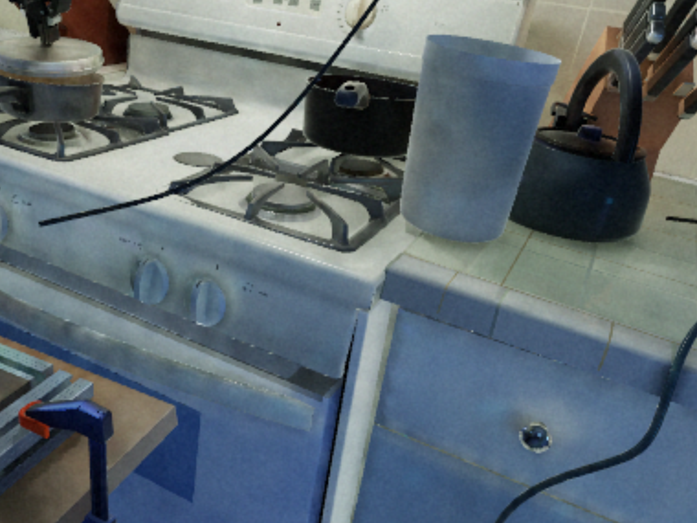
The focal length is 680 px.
Please tell me the depth of the silver pot lid near (x=13, y=50) as seen from the camera.
[A] 190 centimeters
[B] 91 centimeters
[B] 91 centimeters
What is the depth value of the burner grate near (x=323, y=180)?
[A] 45 centimeters
[B] 21 centimeters
[C] 10 centimeters
[D] 94 centimeters
[D] 94 centimeters
Check whether the distance from the camera to the spot at pixel (x=77, y=188) is below 130 centimeters.
[A] Yes
[B] No
[A] Yes
